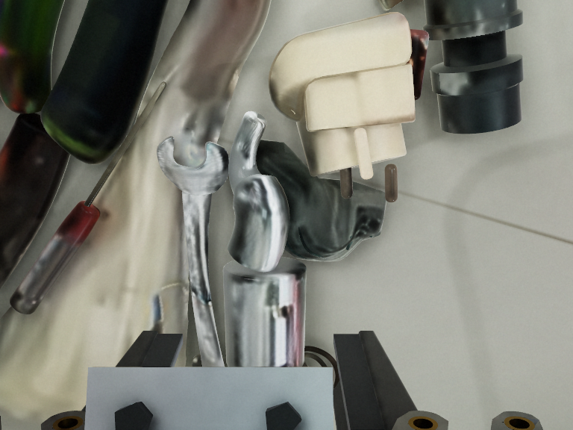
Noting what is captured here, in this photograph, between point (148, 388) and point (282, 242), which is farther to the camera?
point (282, 242)

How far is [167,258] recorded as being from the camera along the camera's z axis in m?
0.263

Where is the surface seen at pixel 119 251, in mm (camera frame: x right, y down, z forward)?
(-65, 14, 259)

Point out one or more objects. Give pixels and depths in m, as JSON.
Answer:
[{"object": "silver open-end wrench", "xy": [199, 204], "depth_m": 0.256}, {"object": "cream plug adapter", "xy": [371, 63], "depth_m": 0.216}, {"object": "grey plastic pipe coupling", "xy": [479, 36], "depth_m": 0.224}, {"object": "red clear screwdriver", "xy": [53, 260], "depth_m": 0.252}, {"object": "chrome pipe fitting", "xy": [277, 313], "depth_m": 0.245}]

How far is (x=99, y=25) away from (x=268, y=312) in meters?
0.116

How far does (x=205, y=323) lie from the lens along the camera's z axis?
272mm

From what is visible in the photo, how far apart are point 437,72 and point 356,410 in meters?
0.130

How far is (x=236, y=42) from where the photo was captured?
0.239 m

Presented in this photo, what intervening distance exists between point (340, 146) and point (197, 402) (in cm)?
16.1

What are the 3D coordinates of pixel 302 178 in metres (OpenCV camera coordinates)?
(0.006, -0.014, 0.253)

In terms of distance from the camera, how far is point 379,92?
0.219 m

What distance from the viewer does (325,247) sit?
0.253 m

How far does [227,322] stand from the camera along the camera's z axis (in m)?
0.255

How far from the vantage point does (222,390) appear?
0.239ft

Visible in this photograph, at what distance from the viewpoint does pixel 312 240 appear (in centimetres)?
25.2

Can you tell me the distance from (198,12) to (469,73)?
0.095 meters

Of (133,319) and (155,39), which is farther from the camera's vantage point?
(133,319)

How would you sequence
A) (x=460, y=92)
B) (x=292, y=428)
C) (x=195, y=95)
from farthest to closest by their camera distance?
(x=195, y=95)
(x=460, y=92)
(x=292, y=428)
